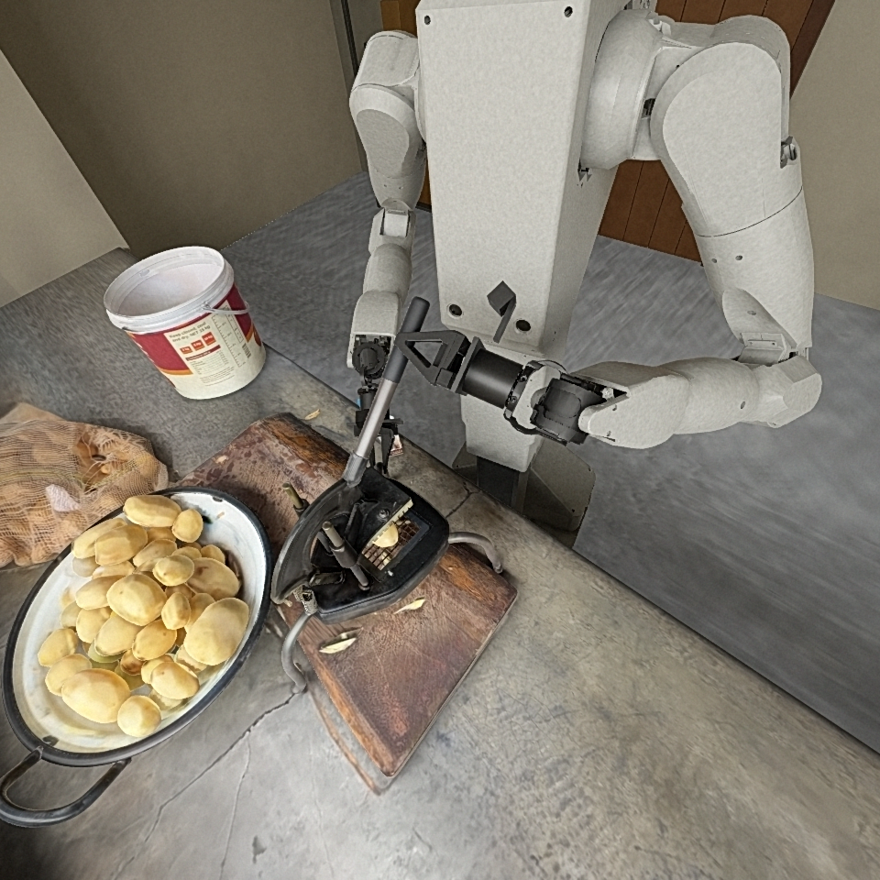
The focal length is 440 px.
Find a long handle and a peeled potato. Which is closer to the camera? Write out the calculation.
Long handle: at (393, 375), depth: about 55.5 cm
Peeled potato: at (146, 648), depth: about 70.7 cm
Depths: 55.5 < 70.7
Answer: long handle
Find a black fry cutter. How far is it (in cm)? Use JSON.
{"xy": [334, 577], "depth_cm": 67.0}
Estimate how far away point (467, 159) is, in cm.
56.0
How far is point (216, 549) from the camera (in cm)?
89.2
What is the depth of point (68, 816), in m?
0.572
